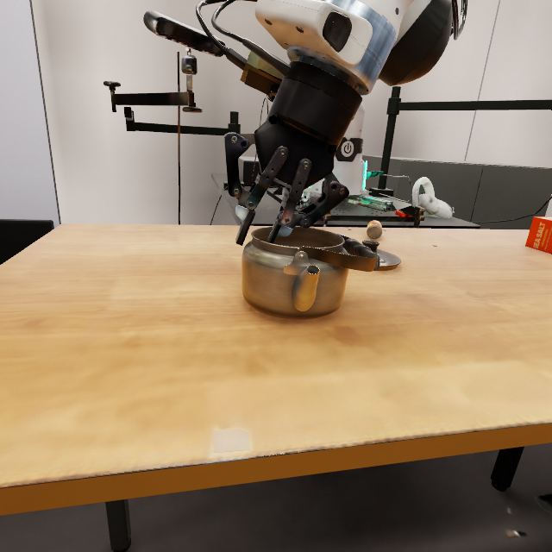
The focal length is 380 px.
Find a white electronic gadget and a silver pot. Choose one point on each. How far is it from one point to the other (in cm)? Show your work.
White electronic gadget: at (442, 209), depth ≈ 100.0 cm
Silver pot: at (321, 266), depth ≈ 35.0 cm
Gap in the image plane ≈ 43.1 cm
Depth gap = 100.0 - 35.0 = 65.0 cm
Total distance = √(gap in the image plane² + depth gap²) = √(43.1² + 65.0²) = 78.0 cm
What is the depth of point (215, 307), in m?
0.390
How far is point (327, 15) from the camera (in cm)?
27.2
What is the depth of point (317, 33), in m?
0.273
